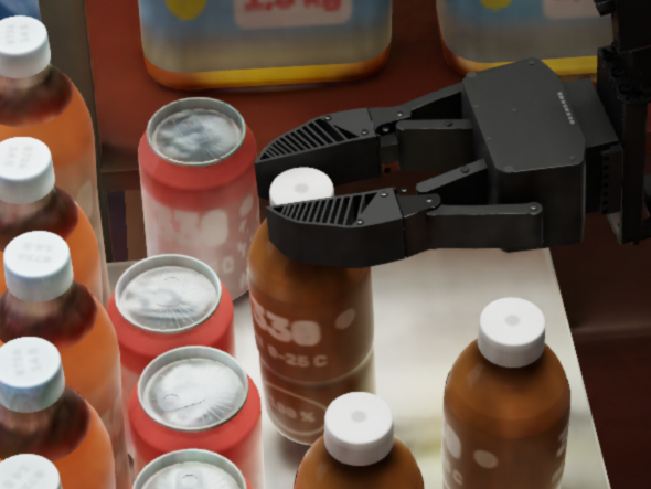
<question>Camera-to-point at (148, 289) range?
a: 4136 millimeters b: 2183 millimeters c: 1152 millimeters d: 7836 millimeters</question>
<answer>c</answer>
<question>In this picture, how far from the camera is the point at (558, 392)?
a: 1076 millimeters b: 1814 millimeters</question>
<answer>a</answer>
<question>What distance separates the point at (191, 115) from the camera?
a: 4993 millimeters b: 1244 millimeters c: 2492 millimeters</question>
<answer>b</answer>
